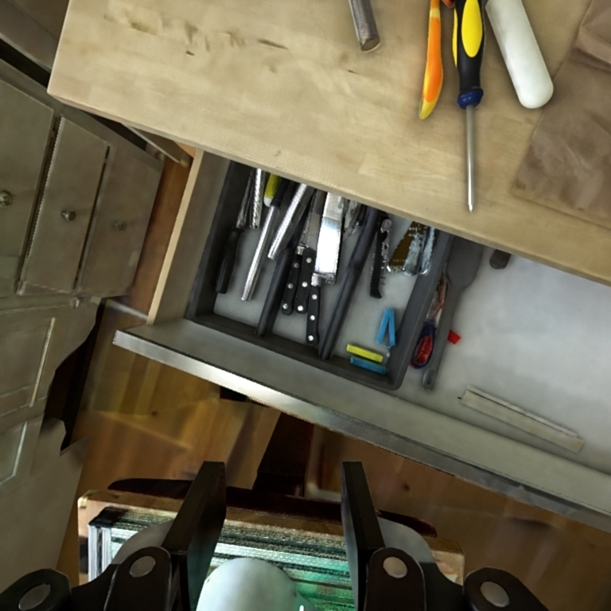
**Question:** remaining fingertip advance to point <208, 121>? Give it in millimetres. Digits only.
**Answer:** 284

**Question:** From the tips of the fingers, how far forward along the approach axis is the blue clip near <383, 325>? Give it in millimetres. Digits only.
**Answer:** 406

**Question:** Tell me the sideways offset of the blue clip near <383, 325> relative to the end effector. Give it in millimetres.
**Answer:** right by 130

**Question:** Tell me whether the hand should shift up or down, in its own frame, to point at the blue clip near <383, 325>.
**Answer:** down

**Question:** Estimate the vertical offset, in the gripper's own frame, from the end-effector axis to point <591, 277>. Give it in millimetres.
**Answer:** up by 56

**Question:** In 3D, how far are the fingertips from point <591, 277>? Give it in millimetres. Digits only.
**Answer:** 385

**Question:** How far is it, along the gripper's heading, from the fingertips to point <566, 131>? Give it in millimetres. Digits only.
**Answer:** 240

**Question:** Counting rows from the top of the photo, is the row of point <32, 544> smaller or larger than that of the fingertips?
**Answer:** larger

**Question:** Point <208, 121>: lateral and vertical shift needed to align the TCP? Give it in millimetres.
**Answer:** left by 98 and up by 221

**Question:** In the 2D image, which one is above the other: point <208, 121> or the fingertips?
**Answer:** point <208, 121>

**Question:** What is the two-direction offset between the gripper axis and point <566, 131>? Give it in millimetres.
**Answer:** right by 259 and up by 196

